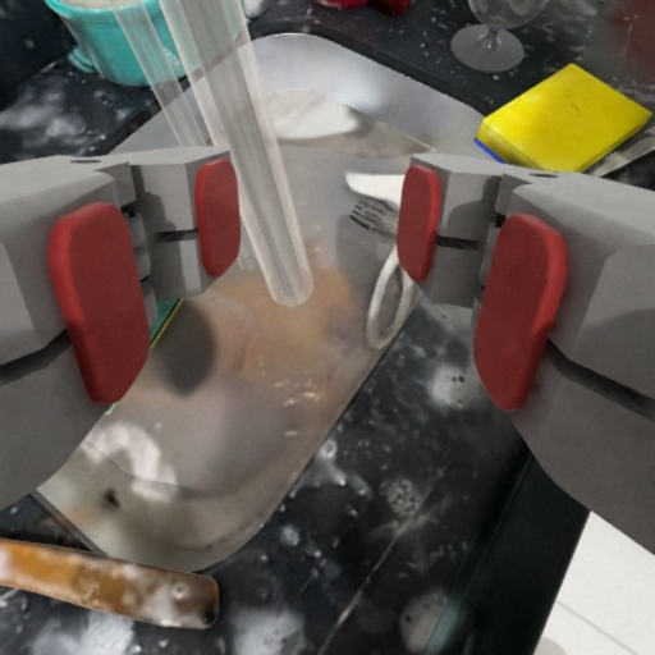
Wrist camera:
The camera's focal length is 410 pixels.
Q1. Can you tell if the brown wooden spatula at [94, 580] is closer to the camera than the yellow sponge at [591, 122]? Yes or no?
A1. Yes.

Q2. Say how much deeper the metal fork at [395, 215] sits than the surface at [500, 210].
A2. Depth difference is 22.0 centimeters.

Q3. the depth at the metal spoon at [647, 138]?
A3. Roughly 31.7 centimeters from the viewpoint.

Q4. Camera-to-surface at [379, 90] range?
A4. I'd say 39.0 centimeters.

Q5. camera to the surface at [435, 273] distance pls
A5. Depth: 11.0 centimeters.

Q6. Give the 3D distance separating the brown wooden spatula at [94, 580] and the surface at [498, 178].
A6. Best guess: 24.1 centimeters.

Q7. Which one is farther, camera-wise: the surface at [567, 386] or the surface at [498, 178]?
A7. The surface at [498, 178], by depth.

